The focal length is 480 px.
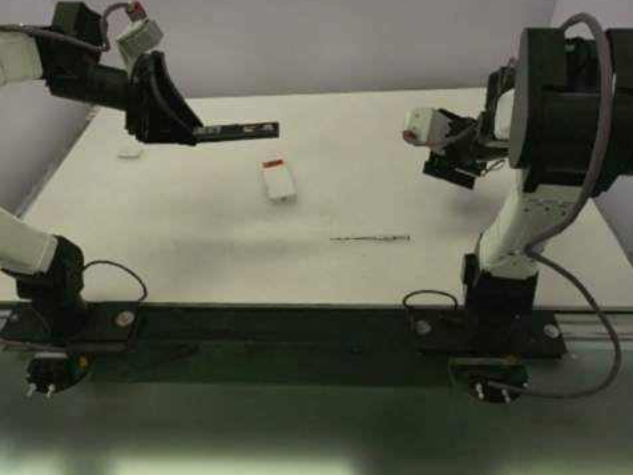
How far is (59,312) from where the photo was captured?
2.161ft

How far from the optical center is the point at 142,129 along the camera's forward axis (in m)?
0.684

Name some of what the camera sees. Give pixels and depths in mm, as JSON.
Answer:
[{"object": "black remote control", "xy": [206, 135], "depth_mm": 721}]

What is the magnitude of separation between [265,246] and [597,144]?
59.2 cm

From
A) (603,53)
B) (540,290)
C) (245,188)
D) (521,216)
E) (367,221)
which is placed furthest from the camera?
(245,188)

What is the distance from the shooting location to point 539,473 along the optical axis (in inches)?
22.14

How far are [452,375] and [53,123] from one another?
3.560 ft

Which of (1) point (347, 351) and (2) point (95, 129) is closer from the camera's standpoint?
(1) point (347, 351)

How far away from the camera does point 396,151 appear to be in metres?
1.056

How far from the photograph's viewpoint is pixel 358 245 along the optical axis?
848mm

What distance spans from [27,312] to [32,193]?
42.3 cm

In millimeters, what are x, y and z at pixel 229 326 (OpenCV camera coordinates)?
(-135, 138, 734)

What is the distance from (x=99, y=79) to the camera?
64.9 centimetres

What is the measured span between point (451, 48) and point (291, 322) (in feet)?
2.787

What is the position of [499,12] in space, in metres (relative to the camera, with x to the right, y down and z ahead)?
(0.427, -0.526, 1.154)

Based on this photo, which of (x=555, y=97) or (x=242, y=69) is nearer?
(x=555, y=97)

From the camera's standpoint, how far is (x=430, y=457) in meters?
0.579

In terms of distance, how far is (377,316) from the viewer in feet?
2.430
